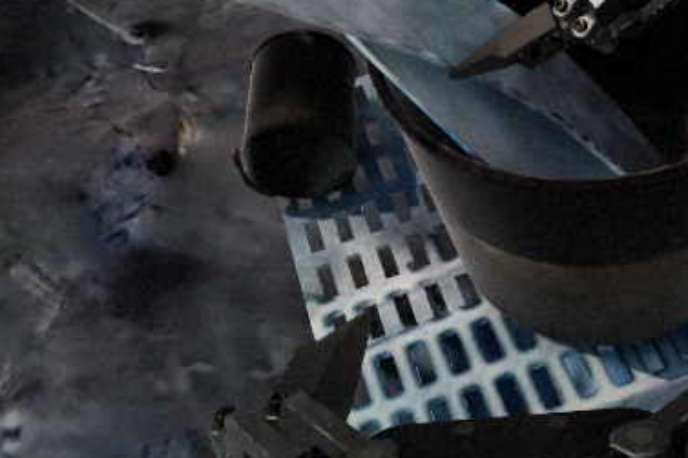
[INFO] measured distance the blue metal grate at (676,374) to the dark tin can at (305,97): 27.0 cm.
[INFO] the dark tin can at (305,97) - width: 7.2 cm.
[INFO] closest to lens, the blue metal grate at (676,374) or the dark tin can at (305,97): The blue metal grate.
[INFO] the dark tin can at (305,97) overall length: 11.6 cm.
